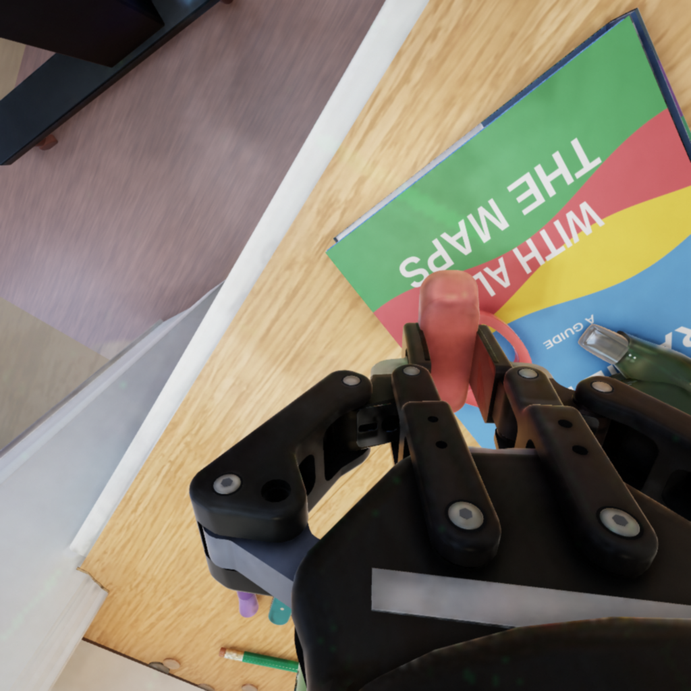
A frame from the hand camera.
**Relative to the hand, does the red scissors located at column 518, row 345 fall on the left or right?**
Right

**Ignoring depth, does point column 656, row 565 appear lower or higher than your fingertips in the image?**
Lower

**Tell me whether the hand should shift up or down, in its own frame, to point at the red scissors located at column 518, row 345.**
Down

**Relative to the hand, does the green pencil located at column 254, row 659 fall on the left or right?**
Left

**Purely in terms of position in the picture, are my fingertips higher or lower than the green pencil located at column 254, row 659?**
Higher

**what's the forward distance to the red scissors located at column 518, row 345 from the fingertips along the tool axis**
0.044 meters

